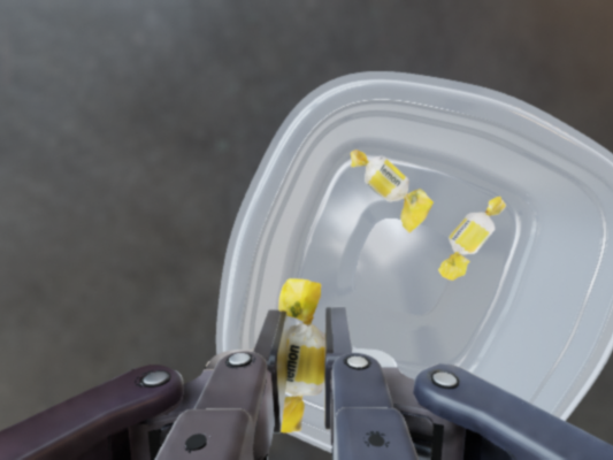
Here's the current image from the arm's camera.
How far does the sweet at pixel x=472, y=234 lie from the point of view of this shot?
~18.7cm

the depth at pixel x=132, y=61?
~19.1cm

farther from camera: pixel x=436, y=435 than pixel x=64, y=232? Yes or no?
no

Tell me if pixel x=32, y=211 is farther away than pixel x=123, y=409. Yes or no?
yes

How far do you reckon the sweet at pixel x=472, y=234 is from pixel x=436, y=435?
~13.6cm

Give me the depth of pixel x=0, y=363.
~22.2cm

